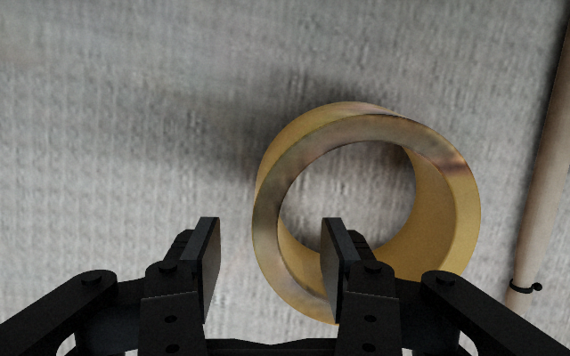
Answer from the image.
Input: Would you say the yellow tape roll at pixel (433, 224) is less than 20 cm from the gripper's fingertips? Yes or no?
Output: Yes.
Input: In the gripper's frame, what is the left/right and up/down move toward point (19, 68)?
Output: Left 11.7 cm, then up 6.3 cm.
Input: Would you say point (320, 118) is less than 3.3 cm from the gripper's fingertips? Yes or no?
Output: No.
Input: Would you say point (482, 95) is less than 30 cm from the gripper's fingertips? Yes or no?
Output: Yes.
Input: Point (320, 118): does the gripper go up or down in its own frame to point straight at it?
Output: Up.
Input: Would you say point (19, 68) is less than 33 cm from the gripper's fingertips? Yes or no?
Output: Yes.
